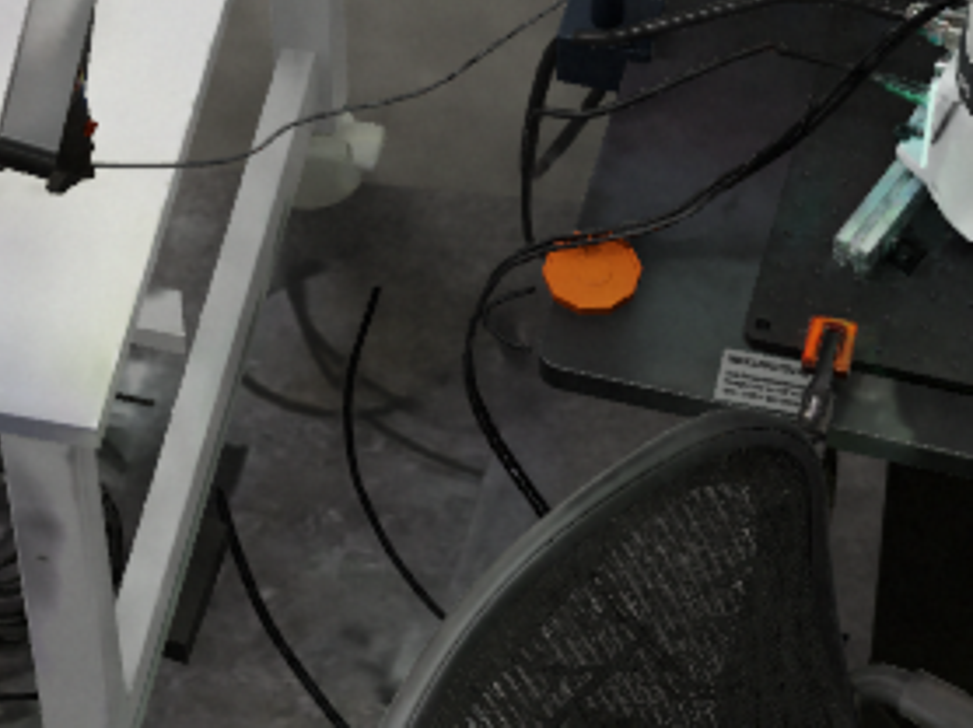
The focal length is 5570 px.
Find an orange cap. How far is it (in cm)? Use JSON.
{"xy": [614, 267], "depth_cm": 368.5}
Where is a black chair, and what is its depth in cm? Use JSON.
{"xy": [481, 631], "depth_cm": 328.6}
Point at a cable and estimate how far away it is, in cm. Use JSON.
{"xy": [656, 29], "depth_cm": 377.9}
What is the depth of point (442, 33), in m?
4.767
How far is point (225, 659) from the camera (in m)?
4.396
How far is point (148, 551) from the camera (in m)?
4.226
